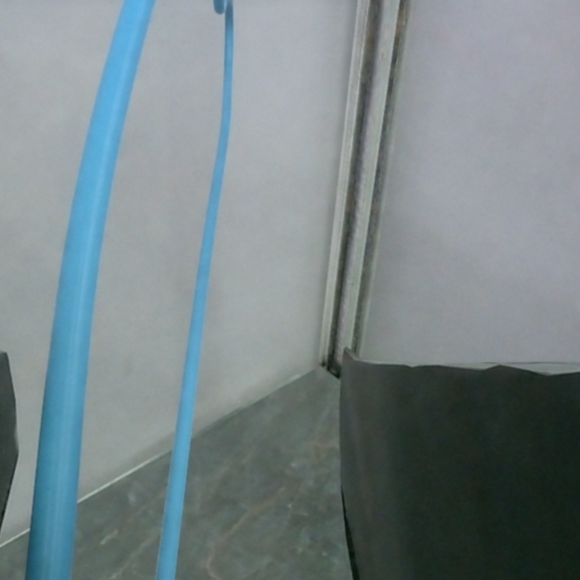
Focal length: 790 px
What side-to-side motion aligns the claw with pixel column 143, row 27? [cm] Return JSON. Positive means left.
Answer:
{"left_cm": 0.4}
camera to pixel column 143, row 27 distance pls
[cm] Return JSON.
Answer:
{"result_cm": 9.2}
